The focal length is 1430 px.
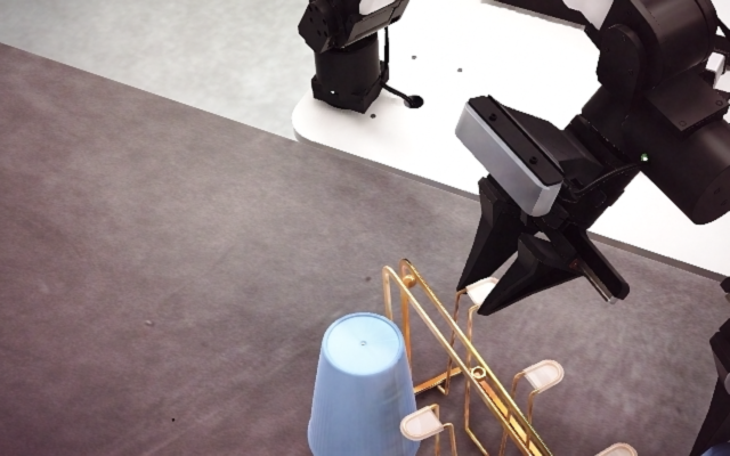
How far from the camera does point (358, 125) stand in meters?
1.33

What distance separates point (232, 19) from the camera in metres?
2.61

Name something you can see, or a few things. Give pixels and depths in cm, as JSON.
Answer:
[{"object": "gold wire cup rack", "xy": [549, 369], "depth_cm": 95.9}]

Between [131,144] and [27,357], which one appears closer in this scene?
[27,357]

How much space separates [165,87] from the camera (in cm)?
249.7

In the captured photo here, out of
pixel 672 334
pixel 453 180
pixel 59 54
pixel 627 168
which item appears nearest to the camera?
pixel 627 168

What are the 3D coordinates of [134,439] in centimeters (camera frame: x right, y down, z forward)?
(-17.9, 16.4, 110.4)

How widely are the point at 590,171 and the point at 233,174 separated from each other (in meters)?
0.45

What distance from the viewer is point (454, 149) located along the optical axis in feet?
4.29

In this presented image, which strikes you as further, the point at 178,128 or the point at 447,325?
the point at 178,128

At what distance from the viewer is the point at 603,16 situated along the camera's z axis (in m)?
0.91

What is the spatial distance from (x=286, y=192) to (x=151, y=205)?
12.1 cm

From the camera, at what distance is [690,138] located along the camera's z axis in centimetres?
89.8

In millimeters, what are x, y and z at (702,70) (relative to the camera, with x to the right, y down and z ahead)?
(219, -103, 928)

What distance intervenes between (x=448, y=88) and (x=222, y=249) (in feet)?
0.93

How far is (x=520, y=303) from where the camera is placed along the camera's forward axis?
1180 mm

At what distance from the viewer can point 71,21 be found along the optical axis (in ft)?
8.63

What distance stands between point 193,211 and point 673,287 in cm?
42.1
